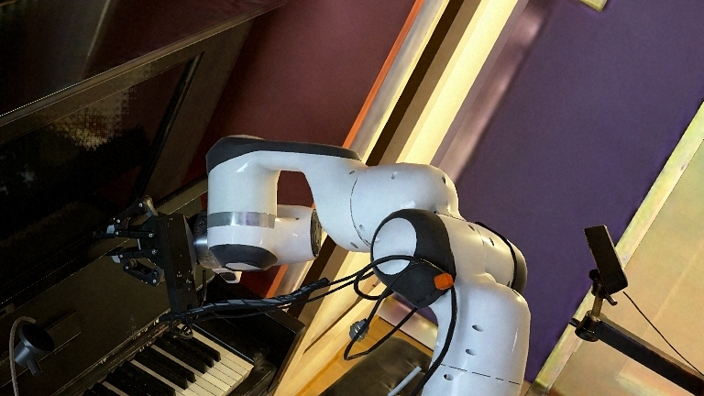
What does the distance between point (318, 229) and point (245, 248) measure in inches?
5.62

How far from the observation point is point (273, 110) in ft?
9.928

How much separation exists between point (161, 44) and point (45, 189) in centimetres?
26.4

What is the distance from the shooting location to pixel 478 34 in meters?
4.175

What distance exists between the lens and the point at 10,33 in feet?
7.218

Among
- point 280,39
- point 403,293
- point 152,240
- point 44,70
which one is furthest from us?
point 280,39

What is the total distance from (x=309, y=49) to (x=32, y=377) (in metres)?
0.863

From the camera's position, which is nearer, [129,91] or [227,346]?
[129,91]

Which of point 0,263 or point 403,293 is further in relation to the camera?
point 0,263

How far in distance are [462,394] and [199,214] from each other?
63.8 cm

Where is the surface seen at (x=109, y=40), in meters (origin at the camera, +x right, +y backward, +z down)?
(-0.331, -2.314, -0.215)

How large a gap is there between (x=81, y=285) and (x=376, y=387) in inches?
43.47

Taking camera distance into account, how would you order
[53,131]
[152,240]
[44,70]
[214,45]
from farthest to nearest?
1. [214,45]
2. [152,240]
3. [53,131]
4. [44,70]

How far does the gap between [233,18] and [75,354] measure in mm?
559

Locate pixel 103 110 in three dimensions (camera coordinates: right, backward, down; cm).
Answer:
(-35.8, -244.0, -12.6)

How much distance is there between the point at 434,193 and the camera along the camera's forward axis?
81.95 inches

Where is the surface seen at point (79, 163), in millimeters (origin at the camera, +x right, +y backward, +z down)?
(-397, -2470, -50)

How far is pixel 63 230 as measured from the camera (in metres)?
2.567

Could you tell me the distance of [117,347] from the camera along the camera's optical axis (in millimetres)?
2606

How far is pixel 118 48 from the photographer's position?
2.306 meters

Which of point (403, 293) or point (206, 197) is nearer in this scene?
point (403, 293)

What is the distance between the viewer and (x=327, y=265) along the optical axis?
12.456ft

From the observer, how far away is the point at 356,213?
212.2cm
